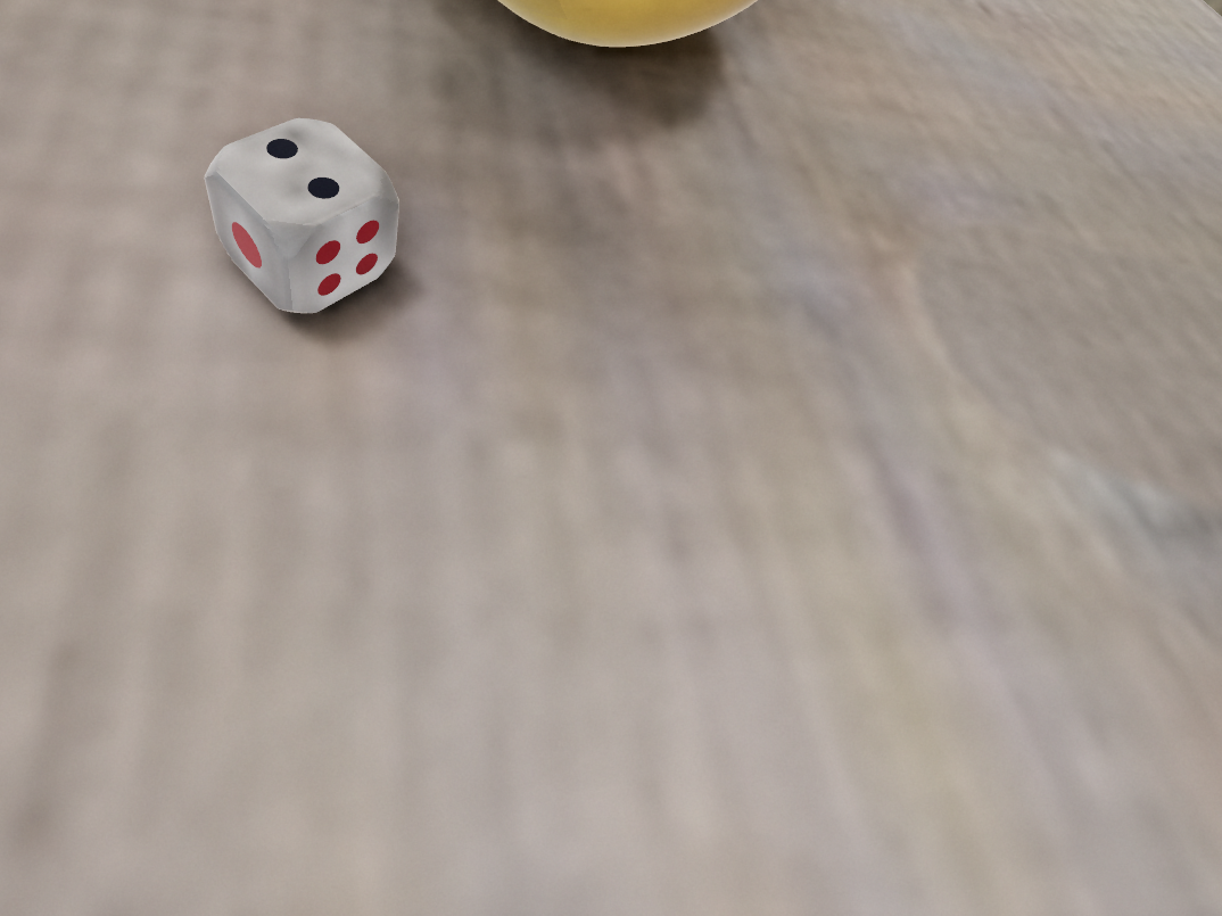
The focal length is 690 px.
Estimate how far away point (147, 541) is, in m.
0.068
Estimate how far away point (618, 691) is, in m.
0.069
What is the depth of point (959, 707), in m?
0.075
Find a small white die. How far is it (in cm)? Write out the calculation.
Pixel: (321, 249)
Opposite edges: (261, 132), (351, 292)
Size in pixels = sqrt((351 - 261)^2 + (292 - 132)^2) = 184 px
Actual size: about 2.1 cm
Depth = focal length * actual size / size in pixels = 690 * 2.1 / 184 = 7.9 cm
